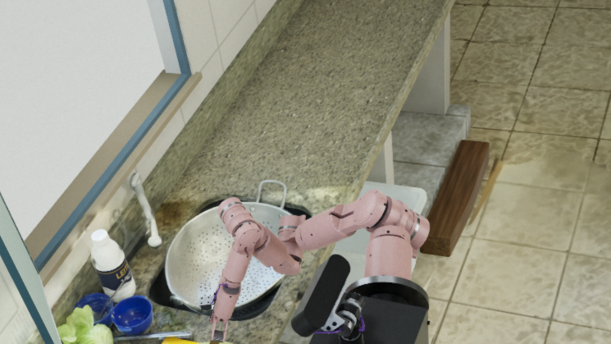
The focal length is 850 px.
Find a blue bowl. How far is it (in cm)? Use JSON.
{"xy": [137, 318], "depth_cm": 228.9}
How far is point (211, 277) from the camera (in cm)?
254.1
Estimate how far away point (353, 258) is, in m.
2.91
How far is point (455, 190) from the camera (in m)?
3.57
